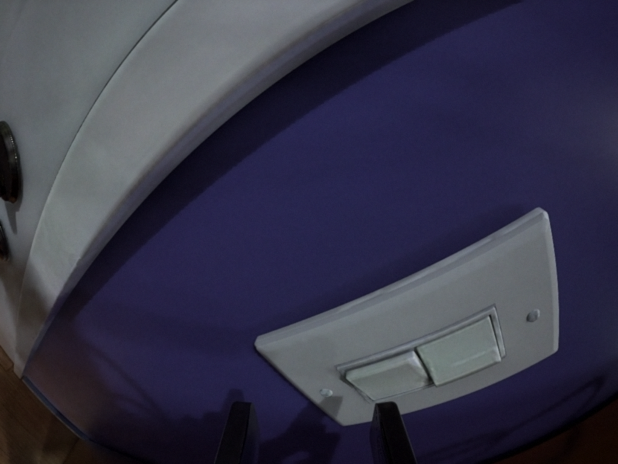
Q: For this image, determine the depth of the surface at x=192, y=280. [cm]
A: It's about 11.4 cm away.
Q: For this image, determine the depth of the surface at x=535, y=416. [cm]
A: It's about 12.5 cm away.
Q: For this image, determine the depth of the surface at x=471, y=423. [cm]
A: It's about 13.1 cm away.
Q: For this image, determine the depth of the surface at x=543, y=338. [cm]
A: It's about 8.5 cm away.
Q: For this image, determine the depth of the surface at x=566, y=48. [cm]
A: It's about 5.0 cm away.
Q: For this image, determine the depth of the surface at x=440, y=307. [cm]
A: It's about 8.6 cm away.
